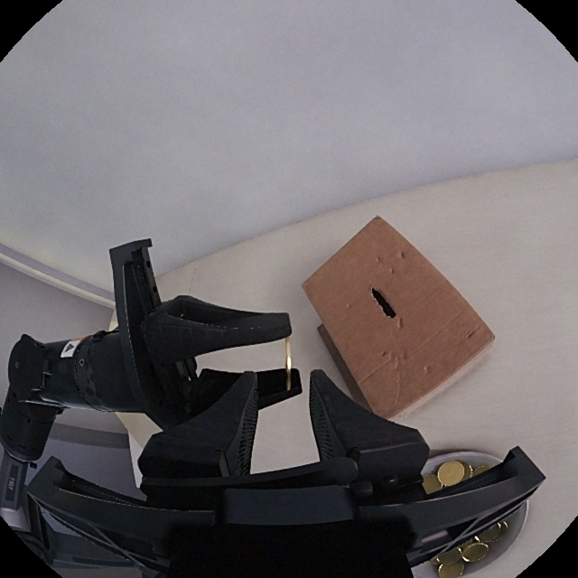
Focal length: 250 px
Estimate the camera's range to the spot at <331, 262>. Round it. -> 31 centimetres
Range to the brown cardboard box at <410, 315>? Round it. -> 22 centimetres
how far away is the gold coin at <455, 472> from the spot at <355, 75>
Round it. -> 48 centimetres
